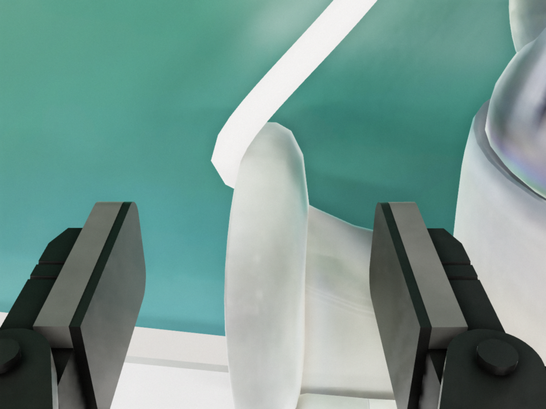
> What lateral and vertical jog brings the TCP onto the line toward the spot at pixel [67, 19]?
5.0 centimetres to the left and 2.8 centimetres up.
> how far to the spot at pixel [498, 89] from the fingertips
About 6.0 centimetres.
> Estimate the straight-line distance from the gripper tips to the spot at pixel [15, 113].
Around 9.2 centimetres, I'd say.
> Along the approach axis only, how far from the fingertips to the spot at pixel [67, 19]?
I'd say 6.4 centimetres.
